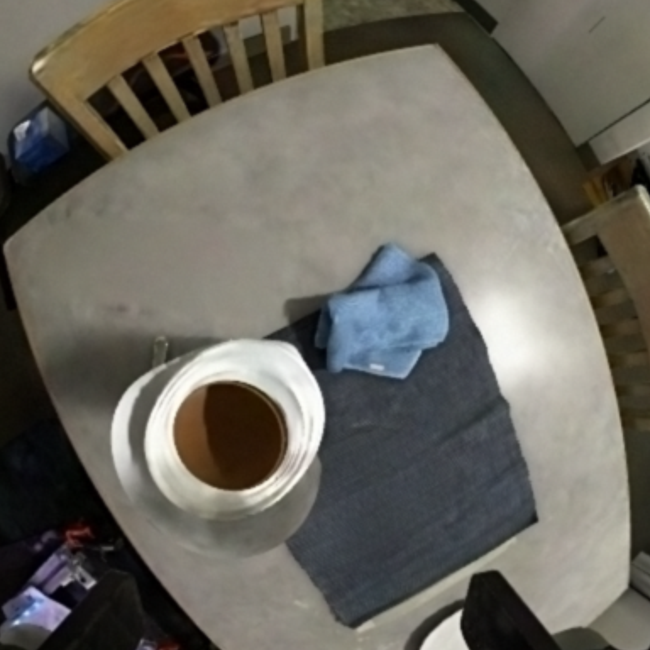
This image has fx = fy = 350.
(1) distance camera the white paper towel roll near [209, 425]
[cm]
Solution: 16 cm.
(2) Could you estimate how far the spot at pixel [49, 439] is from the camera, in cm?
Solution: 38 cm.
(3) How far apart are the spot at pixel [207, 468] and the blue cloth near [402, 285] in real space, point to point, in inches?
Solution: 11 in.
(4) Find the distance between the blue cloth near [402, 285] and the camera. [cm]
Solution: 37 cm.
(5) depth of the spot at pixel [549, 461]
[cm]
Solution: 42 cm.
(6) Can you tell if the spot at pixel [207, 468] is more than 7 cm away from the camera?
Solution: Yep.
